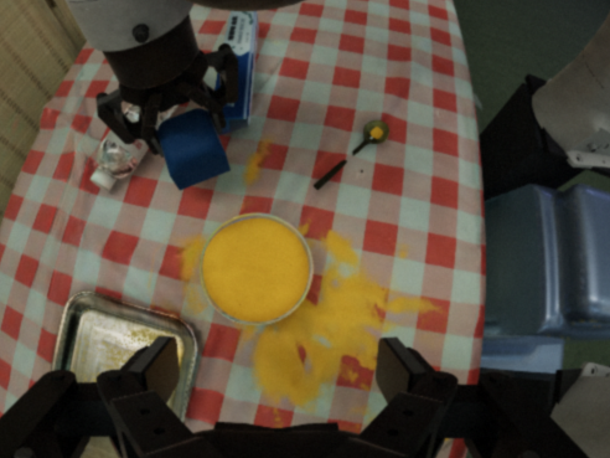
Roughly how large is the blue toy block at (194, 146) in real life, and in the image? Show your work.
Real span ≈ 5.8 cm
Edges: (165, 158), (219, 136)
Span in pixels = sqrt((219 - 165)^2 + (158 - 136)^2) = 58 px
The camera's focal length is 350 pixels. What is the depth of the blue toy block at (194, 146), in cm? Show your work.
Distance from the camera = focal length * real span / span in pixels = 350 * 5.8 / 58 = 35.0 cm
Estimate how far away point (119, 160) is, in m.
0.390
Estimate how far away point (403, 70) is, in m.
0.477
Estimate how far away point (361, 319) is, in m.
0.375
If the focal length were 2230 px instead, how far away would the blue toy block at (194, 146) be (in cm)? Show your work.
Distance from the camera = focal length * real span / span in pixels = 2230 * 5.8 / 58 = 223.0 cm
